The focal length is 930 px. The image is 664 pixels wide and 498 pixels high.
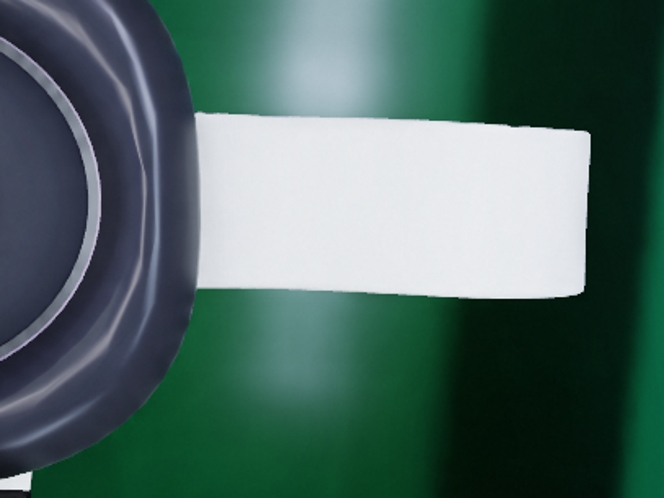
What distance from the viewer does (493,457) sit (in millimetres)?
411

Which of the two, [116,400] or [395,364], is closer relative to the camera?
[116,400]

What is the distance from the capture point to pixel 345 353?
0.38 meters

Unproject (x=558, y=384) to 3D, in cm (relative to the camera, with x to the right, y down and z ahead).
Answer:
(10.5, 6.3, 42.3)

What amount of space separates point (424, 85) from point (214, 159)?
212 mm

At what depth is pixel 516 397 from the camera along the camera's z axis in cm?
41.4

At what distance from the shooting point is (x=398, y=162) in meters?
0.19

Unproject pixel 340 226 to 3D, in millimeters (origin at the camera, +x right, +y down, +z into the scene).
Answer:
(2, -5, 192)

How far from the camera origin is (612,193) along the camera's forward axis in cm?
43.0

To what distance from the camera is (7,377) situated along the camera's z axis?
16.9 centimetres

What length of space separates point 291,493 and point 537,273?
0.21m

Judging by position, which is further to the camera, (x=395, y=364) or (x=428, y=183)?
(x=395, y=364)

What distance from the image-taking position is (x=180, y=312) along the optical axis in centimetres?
18.0

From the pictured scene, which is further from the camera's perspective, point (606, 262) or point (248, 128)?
point (606, 262)

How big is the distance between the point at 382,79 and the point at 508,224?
0.20m

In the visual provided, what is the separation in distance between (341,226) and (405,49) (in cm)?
20.8

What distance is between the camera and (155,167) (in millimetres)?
173
